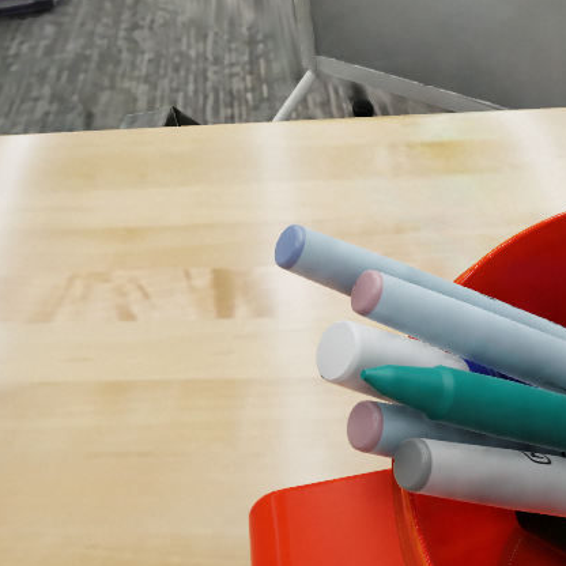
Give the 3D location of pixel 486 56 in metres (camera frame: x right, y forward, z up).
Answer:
(0.414, 1.544, 0.461)

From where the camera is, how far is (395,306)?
130mm

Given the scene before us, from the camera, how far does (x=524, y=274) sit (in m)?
0.176

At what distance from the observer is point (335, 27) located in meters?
1.768

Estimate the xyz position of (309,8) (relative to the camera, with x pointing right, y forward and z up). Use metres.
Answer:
(0.062, 1.780, 0.639)

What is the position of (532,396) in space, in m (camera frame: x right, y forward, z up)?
(0.042, 0.131, -0.019)

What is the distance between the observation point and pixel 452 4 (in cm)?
152.1

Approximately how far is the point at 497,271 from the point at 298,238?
0.059 metres

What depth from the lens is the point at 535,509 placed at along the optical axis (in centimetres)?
13.0

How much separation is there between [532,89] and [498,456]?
1527 mm

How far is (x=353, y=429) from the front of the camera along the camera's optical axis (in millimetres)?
126

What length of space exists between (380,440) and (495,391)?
0.069 feet

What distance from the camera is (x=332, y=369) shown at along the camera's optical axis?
0.411ft

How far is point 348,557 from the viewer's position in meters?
0.132

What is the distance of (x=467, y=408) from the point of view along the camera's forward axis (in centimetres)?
12.4
